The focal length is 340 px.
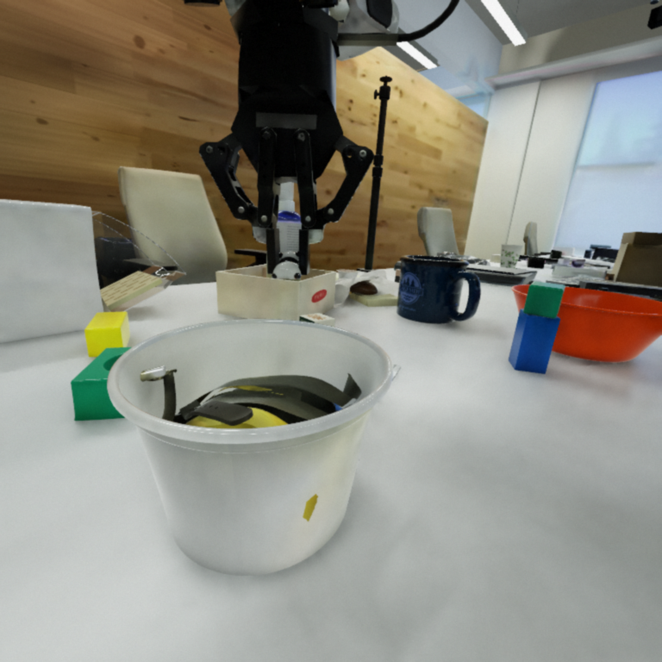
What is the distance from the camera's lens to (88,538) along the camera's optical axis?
0.145 m

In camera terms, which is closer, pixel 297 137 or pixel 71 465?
pixel 71 465

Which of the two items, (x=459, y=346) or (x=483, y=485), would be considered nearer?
(x=483, y=485)

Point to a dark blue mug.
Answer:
(429, 288)

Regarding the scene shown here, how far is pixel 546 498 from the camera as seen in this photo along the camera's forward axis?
184 mm

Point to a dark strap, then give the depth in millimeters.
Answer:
(221, 411), 114 millimeters

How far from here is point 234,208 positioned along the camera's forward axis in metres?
0.266

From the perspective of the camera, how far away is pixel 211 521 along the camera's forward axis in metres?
0.120

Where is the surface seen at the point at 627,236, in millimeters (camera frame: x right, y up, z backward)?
(1041, 331, -1186)

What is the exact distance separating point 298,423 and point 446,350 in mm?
337

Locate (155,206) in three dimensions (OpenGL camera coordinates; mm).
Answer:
(-783, 556, -1510)

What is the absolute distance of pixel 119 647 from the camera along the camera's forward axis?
0.110 metres

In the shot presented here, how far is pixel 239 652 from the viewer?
0.361ft

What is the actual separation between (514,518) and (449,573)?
0.052m

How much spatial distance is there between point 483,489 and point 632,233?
1.400 meters

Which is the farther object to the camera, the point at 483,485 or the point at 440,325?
the point at 440,325

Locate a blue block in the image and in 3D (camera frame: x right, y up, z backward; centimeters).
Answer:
(528, 332), at (20.0, -0.1, -34.2)

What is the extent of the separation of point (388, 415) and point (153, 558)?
0.550 ft

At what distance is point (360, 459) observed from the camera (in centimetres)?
20.6

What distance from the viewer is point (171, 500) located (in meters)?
0.125
